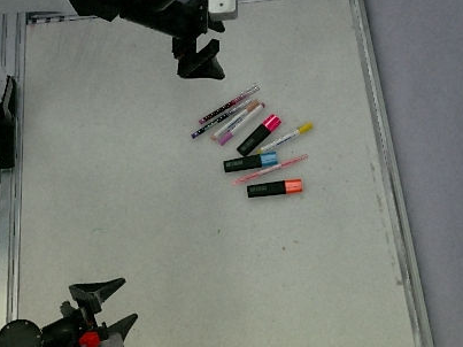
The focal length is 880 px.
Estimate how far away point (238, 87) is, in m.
1.80
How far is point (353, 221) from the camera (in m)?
1.65
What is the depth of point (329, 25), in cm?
186.9
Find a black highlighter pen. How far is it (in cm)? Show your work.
Location: (255, 189)
Edges: (247, 191), (285, 187)
Span in pixels = sqrt((285 - 247)**2 + (191 - 187)**2) = 38 px
Actual span ~ 7.5 cm
Depth = focal length * actual span / span in pixels = 880 * 7.5 / 38 = 173.7 cm
